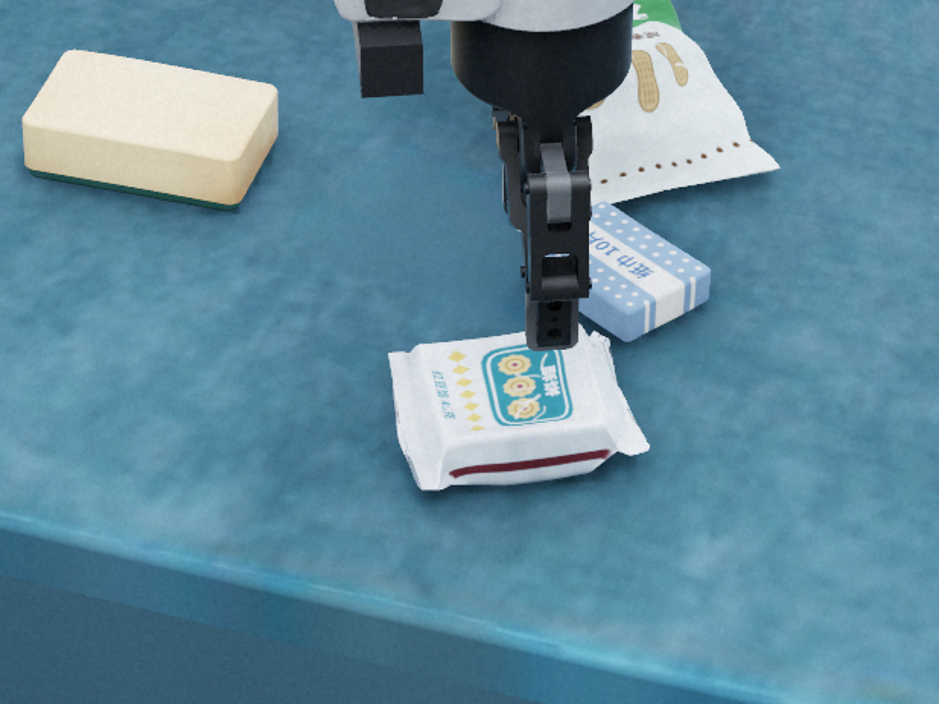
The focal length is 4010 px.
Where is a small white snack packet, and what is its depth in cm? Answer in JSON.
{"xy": [502, 417], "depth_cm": 176.2}
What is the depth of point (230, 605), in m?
1.728
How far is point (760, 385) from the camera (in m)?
1.823
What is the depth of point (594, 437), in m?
1.753
